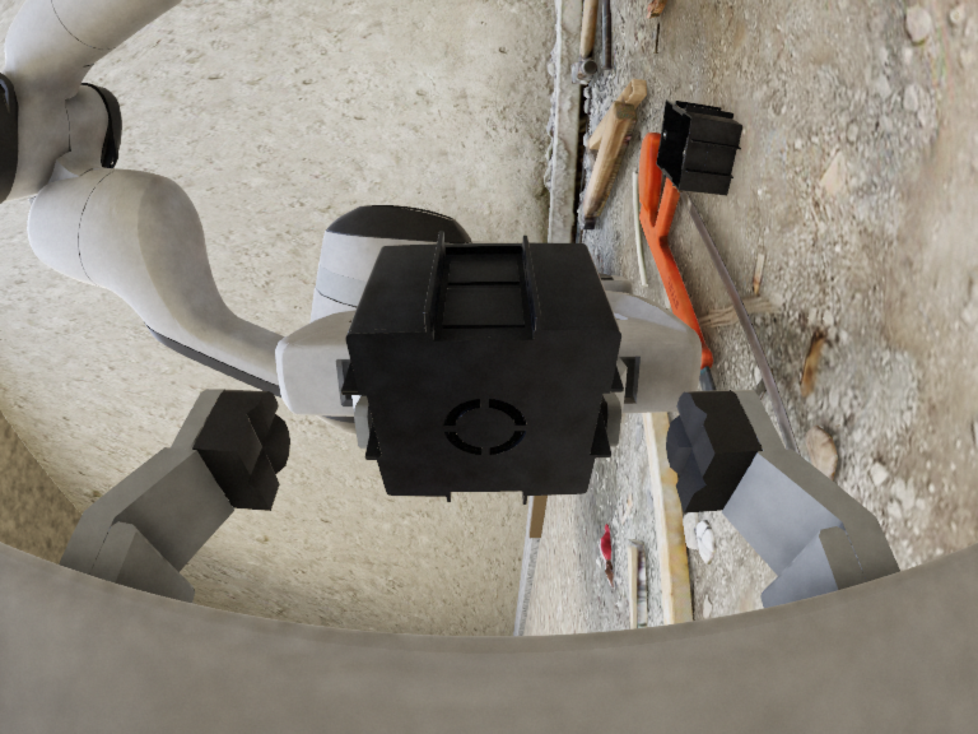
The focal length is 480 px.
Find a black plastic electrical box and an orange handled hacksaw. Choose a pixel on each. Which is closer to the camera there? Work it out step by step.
Black plastic electrical box: pixel (536, 372), depth ≈ 11.5 cm
Orange handled hacksaw: pixel (651, 182), depth ≈ 49.4 cm
Depths: 11.5 < 49.4
Closer to the camera: black plastic electrical box
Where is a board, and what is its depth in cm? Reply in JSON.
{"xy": [638, 571], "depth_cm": 55.1}
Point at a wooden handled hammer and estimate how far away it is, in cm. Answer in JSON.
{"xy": [587, 68], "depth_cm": 67.6}
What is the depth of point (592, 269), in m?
0.129
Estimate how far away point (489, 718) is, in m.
0.035
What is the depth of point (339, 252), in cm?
31.6
